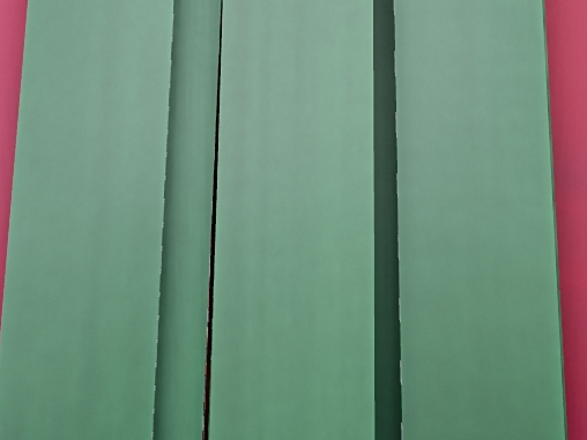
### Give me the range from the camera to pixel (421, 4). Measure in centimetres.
about 13.0 centimetres

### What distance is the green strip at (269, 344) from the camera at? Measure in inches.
about 4.5 inches

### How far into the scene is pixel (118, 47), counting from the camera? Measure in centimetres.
about 12.8 centimetres

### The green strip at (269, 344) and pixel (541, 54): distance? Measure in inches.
about 1.7 inches

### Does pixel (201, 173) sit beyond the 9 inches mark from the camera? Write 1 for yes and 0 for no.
0

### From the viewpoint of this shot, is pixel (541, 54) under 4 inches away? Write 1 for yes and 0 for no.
0

